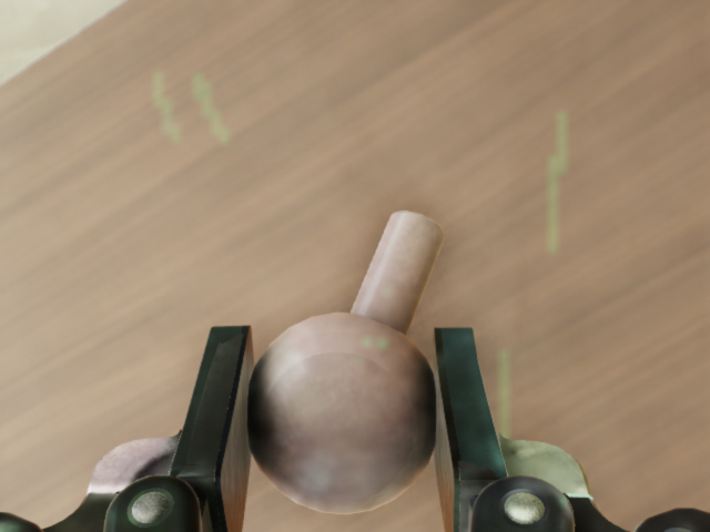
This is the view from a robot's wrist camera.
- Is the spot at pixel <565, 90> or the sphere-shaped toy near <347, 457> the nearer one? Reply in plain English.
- The sphere-shaped toy near <347, 457>.
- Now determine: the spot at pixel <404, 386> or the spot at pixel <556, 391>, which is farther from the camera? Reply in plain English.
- I'd go with the spot at pixel <556, 391>.
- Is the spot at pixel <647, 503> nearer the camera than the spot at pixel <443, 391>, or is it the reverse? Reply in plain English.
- The spot at pixel <443, 391> sits closer.
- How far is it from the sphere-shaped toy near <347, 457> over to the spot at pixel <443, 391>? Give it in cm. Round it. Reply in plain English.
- I'd say 2 cm.
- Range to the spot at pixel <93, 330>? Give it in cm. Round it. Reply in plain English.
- Somewhere near 18 cm.
